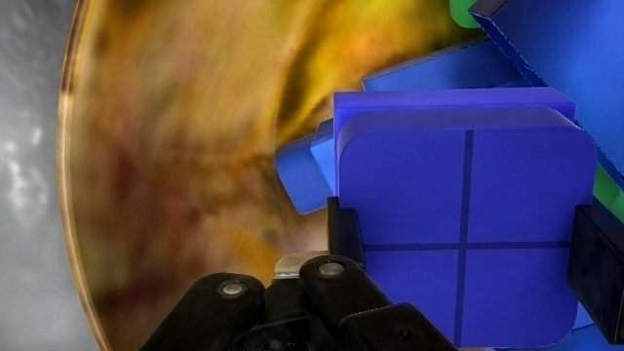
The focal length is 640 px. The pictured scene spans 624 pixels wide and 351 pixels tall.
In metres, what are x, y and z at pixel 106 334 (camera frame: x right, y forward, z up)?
(-0.072, 0.224, -0.056)

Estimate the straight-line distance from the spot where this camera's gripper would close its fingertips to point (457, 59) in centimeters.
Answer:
9.9

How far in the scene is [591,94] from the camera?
0.710ft

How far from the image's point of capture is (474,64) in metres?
0.248

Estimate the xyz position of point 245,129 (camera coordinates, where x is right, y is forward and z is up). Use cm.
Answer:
(-2.8, 27.1, 2.0)

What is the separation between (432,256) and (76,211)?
0.118m

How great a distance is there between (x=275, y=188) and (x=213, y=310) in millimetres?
183

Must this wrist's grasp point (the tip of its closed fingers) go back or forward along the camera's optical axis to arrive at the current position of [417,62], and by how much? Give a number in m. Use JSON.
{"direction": "forward", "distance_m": 0.080}

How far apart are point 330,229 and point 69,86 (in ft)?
0.328

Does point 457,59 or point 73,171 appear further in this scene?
point 457,59

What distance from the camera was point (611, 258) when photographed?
0.442ft

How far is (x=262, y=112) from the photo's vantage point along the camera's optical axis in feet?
0.900

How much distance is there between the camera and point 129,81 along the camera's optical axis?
211 mm

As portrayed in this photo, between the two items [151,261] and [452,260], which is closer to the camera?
[452,260]

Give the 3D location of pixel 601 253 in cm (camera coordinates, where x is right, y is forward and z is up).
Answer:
(6.3, 14.0, -1.7)

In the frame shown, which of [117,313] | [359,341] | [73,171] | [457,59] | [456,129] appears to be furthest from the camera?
[457,59]

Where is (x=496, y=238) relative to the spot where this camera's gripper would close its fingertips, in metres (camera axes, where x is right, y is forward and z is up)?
(0.008, -0.013, -0.003)

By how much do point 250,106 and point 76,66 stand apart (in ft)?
0.291

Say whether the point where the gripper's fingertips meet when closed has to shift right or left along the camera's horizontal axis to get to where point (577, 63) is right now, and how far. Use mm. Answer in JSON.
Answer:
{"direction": "right", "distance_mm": 51}

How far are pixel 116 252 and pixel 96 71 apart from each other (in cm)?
6.6

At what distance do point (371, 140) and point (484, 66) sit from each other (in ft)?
0.385

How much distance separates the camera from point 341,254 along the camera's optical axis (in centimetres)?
13.2

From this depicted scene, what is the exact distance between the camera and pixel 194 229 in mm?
259

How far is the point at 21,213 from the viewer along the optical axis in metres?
0.305

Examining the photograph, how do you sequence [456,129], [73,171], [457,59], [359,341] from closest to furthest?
[359,341] → [456,129] → [73,171] → [457,59]

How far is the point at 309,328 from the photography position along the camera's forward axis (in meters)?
0.118

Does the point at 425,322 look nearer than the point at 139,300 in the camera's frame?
Yes
